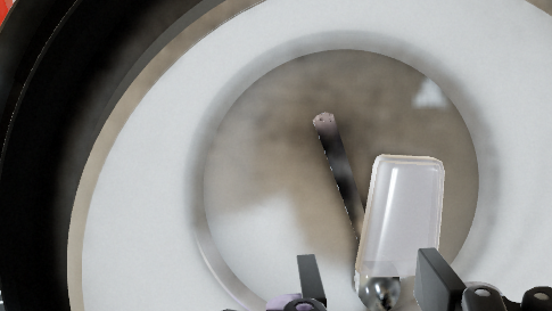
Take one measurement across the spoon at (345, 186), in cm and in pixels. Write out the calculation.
Real span ≈ 8.0 cm
Opposite edges: (321, 113), (361, 233)
Span in pixels = √((361 − 321)² + (233 − 113)²) = 126 px
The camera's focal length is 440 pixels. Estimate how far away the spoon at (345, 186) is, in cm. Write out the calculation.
Distance from the camera = focal length × real span ÷ span in pixels = 440 × 8.0 ÷ 126 = 27.9 cm
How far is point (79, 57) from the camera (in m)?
0.119
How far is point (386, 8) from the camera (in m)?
0.162
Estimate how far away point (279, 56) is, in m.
0.255
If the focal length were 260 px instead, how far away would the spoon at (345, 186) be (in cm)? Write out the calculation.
Distance from the camera = focal length × real span ÷ span in pixels = 260 × 8.0 ÷ 126 = 16.5 cm
